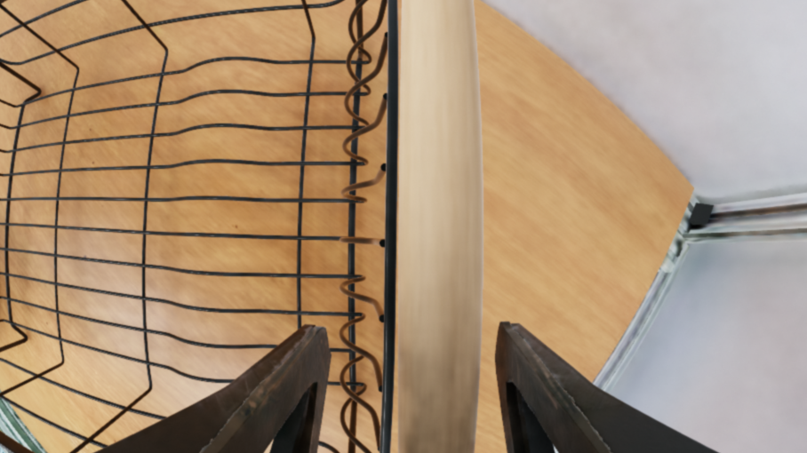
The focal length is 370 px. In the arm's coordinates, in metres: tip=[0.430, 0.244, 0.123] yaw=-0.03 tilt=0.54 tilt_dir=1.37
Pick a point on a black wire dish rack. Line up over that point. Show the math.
Black wire dish rack: pixel (447, 107)
Where the gripper would land: (390, 275)
Gap right in the picture ~ 0.005 m
Gap up in the picture ~ 0.055 m
Picture right, in the arm's axes = (cos(yaw), sin(yaw)) = (cos(-0.03), sin(-0.03)) = (1.000, -0.030)
Picture up, in the arm's axes = (-sin(yaw), cos(yaw)) = (0.030, 1.000)
Move = gap right * picture right + gap up * picture up = 0.005 * (1.000, -0.030) + 0.055 * (0.030, 1.000) = (0.007, 0.055) m
Goal = tip + move = (0.430, 0.244) + (0.007, 0.055) = (0.437, 0.299) m
Length of the move = sqrt(0.007**2 + 0.055**2) = 0.055 m
Lined up to begin with (within 0.02 m)? 0.055 >= 0.02, so no
